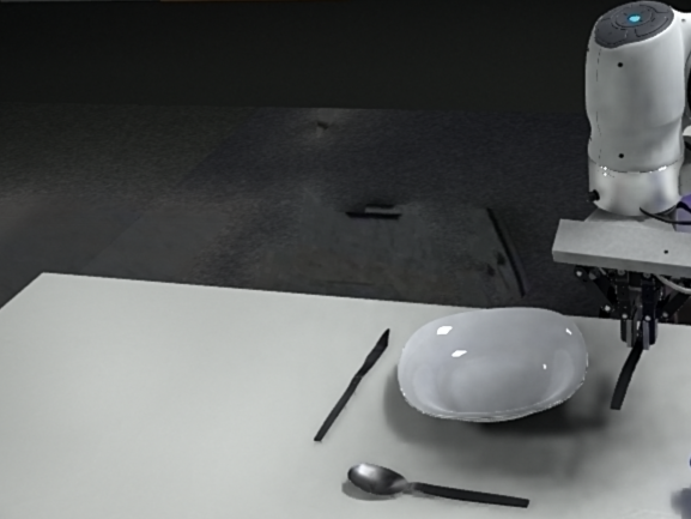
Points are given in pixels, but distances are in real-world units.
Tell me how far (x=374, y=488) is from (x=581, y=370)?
25.6 centimetres

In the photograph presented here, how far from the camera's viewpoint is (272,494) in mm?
1244

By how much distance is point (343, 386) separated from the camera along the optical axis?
1391 millimetres

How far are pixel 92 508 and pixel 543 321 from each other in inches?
21.10

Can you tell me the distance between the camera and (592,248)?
3.482 ft

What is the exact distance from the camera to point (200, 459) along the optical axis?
4.319ft

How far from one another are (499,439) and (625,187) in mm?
331

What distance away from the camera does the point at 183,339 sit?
5.054ft

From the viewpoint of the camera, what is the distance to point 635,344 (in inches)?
47.63

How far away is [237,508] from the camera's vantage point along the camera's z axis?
4.048 ft

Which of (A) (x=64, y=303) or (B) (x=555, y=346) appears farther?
(A) (x=64, y=303)

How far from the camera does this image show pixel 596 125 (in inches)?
41.57

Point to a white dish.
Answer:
[499, 382]

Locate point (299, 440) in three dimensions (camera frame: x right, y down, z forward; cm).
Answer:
(-4.9, 19.8, 131.6)

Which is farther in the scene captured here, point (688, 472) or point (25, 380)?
point (25, 380)

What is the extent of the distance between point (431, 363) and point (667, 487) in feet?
1.070

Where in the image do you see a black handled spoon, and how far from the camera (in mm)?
[362, 475], 1232 mm

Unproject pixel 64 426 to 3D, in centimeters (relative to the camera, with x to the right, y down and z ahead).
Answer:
(-32.4, 19.3, 141.7)
